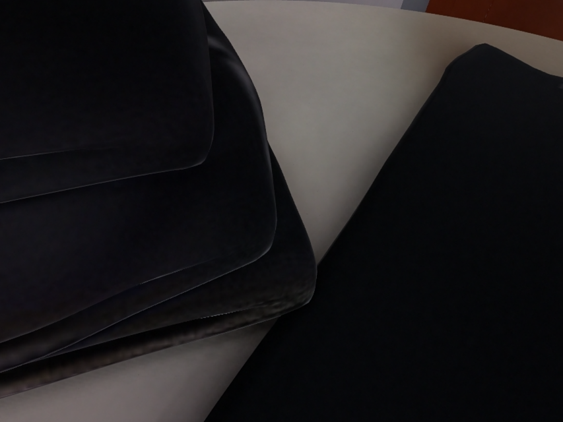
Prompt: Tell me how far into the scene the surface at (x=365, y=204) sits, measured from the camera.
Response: 18.1 cm

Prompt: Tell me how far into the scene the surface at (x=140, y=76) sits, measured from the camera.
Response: 8.2 cm

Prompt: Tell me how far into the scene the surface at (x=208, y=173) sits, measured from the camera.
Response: 10.1 cm

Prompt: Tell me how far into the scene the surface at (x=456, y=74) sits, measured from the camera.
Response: 29.6 cm

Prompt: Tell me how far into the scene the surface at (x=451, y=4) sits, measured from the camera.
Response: 157.7 cm

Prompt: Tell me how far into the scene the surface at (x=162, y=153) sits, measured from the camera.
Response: 9.0 cm

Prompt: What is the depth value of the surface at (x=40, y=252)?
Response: 8.2 cm

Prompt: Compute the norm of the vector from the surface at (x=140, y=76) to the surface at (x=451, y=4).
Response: 178.5 cm

